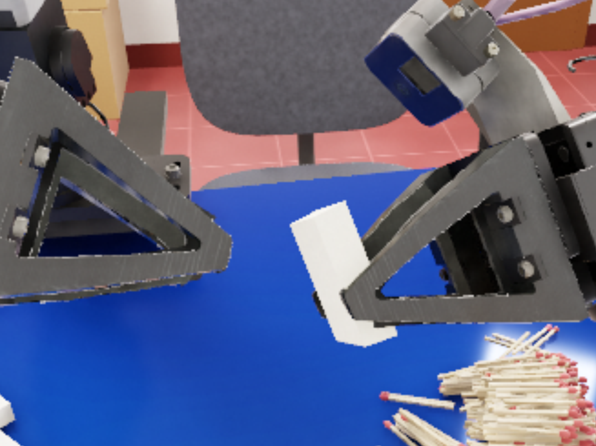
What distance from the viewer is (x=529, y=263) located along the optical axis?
274mm

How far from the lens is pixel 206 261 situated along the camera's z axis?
25.3 centimetres

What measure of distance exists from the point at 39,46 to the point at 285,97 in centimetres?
104.9

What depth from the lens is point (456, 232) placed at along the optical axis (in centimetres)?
33.2

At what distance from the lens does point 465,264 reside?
0.332 meters

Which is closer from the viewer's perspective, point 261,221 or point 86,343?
point 86,343

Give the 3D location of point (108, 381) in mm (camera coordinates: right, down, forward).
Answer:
(-110, 93, 469)

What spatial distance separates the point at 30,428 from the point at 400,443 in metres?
0.202

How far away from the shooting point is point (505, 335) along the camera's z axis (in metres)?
0.492

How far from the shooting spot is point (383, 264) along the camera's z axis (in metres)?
0.275

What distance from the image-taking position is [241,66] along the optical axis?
1.483 meters

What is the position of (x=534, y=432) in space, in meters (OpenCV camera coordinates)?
(0.116, 0.102, 0.380)

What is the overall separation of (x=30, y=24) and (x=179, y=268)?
27.7 centimetres

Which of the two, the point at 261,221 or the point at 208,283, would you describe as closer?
the point at 208,283

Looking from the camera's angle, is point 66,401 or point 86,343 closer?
point 66,401

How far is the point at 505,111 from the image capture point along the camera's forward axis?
1.073ft

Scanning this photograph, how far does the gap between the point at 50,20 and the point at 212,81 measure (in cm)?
100.1
